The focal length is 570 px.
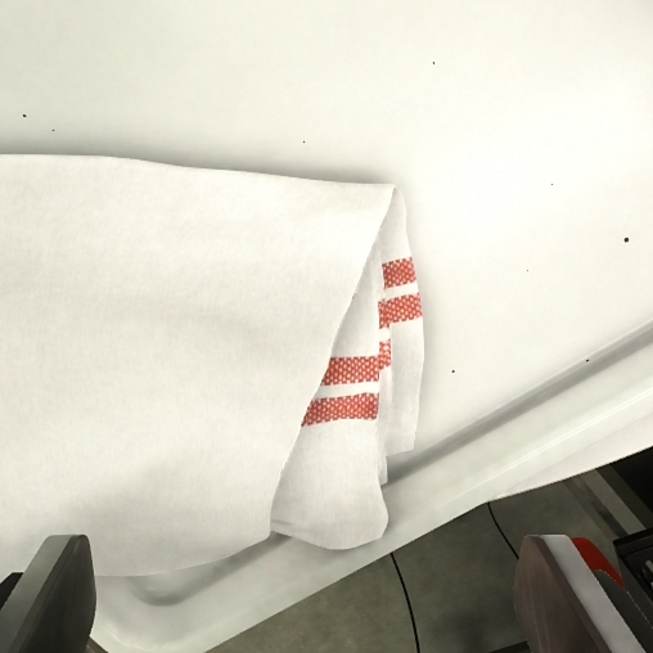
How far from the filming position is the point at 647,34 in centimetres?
19.6

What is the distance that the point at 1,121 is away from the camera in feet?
0.635

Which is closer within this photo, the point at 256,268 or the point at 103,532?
the point at 256,268

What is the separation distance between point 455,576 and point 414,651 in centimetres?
22.1

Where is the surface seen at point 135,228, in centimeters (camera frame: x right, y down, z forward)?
(-6.6, -3.4, 19.1)

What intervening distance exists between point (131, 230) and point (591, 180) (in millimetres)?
167

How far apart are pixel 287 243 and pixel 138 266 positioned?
5.6 cm

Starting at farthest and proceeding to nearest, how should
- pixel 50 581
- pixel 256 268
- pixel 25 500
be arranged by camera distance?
pixel 25 500
pixel 256 268
pixel 50 581

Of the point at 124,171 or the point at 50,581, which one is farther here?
the point at 124,171

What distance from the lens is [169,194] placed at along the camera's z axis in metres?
0.191

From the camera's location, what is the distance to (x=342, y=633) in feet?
4.112

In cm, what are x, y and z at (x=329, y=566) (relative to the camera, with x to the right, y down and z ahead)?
(0.1, 10.0, 23.8)

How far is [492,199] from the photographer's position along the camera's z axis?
21.3 centimetres

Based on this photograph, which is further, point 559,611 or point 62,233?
point 62,233

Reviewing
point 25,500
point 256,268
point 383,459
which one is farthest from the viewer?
point 383,459

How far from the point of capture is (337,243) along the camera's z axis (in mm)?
173

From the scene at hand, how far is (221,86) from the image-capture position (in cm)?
19.4

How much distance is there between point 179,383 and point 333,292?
6.7cm

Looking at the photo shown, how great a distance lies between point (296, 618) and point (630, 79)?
49.94 inches

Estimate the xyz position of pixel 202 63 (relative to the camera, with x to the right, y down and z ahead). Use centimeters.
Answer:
(-4.3, -9.1, 19.1)

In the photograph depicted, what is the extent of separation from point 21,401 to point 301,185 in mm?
129

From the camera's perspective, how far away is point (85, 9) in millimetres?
183

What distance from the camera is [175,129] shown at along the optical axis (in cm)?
19.8
